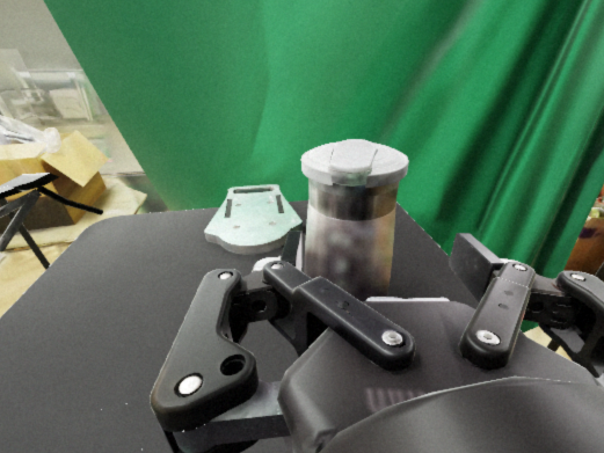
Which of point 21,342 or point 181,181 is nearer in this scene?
point 21,342

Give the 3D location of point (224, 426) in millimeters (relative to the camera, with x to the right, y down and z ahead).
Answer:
(-18, 49, 66)

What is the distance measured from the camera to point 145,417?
0.928 ft

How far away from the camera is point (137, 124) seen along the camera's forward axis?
38.04 inches

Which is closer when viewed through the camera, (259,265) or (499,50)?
(259,265)

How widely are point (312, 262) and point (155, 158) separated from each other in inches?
37.30

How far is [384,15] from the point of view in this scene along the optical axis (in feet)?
1.743

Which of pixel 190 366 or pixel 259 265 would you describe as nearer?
pixel 190 366

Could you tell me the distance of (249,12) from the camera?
0.630m

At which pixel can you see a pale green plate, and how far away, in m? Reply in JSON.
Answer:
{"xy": [268, 214], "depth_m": 0.606}

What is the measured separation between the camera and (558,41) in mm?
474

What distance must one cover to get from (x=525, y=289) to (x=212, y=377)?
99 millimetres

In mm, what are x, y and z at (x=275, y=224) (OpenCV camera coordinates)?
(-49, 0, 580)

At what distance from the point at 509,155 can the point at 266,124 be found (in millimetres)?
566

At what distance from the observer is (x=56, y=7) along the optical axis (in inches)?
32.81

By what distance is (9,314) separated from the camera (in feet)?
1.383

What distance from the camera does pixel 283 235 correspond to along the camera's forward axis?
1.744ft

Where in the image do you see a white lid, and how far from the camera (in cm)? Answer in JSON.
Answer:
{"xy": [348, 159], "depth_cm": 20.7}

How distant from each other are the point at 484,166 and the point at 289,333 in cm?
67.3
